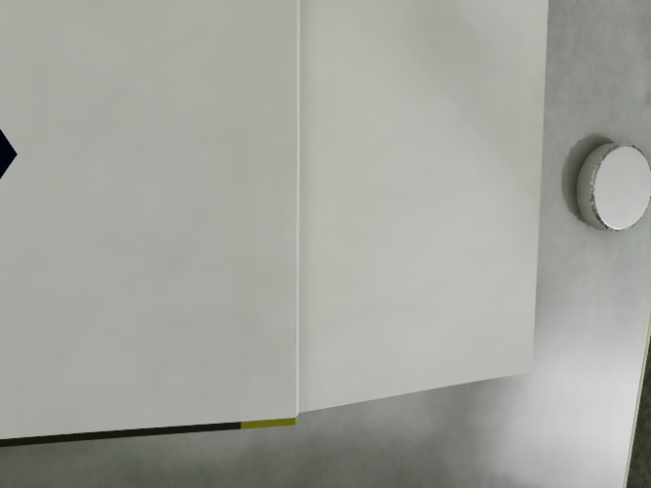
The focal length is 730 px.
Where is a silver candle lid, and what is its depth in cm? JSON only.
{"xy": [607, 181], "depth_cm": 51.4}
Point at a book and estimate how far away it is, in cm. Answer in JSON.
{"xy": [218, 51], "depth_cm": 31.2}
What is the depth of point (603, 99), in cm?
52.3
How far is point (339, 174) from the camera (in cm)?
34.0
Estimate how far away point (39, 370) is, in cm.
31.4
